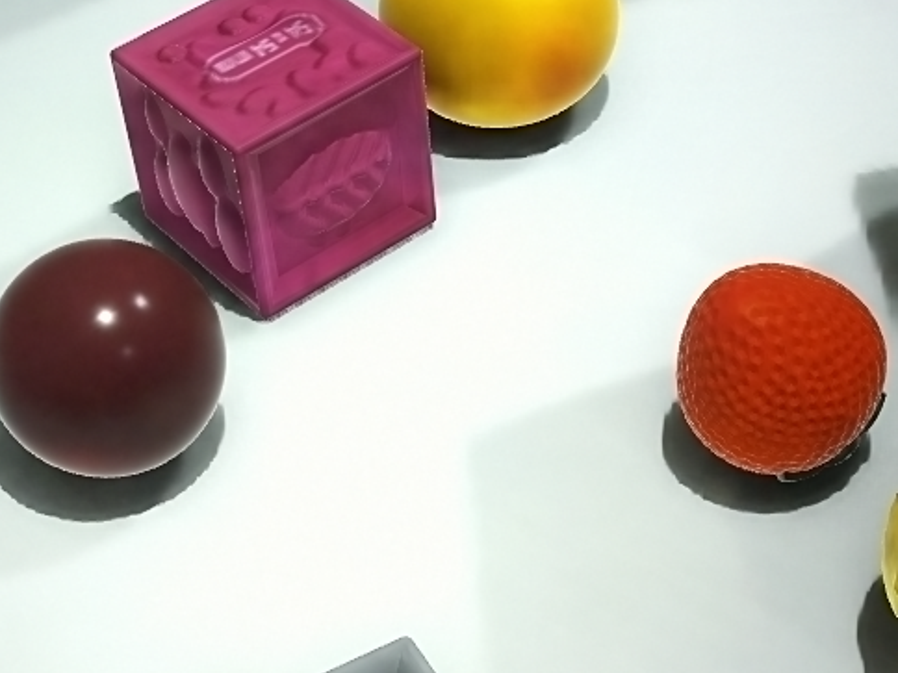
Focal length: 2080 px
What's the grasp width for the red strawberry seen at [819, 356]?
around 4.4 centimetres
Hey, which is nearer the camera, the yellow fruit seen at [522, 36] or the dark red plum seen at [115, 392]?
the dark red plum
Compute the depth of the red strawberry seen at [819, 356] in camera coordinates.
around 41.6 centimetres
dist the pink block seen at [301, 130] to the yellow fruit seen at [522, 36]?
around 6.8 centimetres
